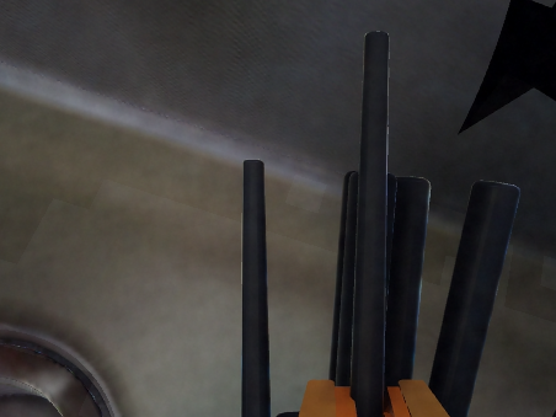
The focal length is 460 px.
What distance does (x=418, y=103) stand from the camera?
0.172 m

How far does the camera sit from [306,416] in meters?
0.061

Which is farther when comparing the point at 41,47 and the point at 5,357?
the point at 41,47

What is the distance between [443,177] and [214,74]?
0.106 metres

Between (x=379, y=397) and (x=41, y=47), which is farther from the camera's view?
(x=41, y=47)

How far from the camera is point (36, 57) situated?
228 mm

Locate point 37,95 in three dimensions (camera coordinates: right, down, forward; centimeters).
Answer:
(-11.1, -5.1, 23.7)

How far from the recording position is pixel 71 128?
230 millimetres

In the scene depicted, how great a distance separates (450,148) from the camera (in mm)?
185

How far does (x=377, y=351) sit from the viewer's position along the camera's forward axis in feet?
0.213

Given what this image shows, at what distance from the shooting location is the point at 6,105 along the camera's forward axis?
23.4cm

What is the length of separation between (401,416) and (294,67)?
143mm

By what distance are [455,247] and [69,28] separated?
0.624 feet

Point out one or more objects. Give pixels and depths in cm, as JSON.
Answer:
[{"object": "black chopstick", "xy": [365, 244], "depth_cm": 6.5}]

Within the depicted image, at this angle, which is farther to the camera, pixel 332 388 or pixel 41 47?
pixel 41 47

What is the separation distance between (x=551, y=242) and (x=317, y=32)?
150mm

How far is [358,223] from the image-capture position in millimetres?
66

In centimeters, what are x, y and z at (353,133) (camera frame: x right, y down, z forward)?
(3.3, -3.1, 19.8)
